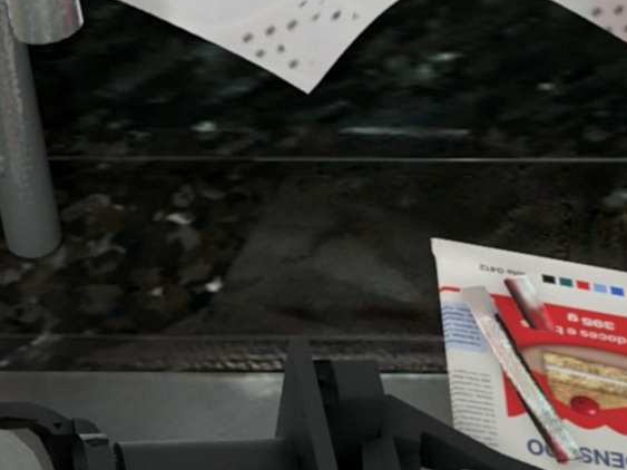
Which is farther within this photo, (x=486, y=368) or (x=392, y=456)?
(x=486, y=368)

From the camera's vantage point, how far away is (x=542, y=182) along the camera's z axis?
1247 millimetres

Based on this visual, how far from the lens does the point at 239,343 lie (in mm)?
1196

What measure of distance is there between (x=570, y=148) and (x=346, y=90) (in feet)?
0.31

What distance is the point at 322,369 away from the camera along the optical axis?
37.71 inches

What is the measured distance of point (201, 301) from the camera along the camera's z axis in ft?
3.98

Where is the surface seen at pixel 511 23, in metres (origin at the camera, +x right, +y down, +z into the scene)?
(0.079, -0.084, 1.222)

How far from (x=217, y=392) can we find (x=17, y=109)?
14.0 centimetres

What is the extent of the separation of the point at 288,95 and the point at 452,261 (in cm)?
21.3

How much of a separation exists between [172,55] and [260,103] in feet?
0.14

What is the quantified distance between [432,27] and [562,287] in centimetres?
19.8

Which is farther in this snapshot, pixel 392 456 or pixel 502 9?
pixel 502 9

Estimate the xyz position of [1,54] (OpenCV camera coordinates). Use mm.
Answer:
(-119, -69, 1163)

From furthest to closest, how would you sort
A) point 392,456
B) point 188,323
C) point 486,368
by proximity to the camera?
point 188,323
point 486,368
point 392,456

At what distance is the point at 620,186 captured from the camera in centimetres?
124.1

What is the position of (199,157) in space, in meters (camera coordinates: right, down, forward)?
(-0.047, -0.032, 1.262)

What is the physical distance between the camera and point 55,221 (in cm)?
123.1

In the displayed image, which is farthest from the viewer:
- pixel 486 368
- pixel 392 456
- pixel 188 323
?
pixel 188 323

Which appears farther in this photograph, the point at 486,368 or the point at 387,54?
the point at 387,54

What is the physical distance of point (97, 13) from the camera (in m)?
1.24

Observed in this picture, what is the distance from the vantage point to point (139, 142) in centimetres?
127.2

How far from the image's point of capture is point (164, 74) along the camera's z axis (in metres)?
1.26
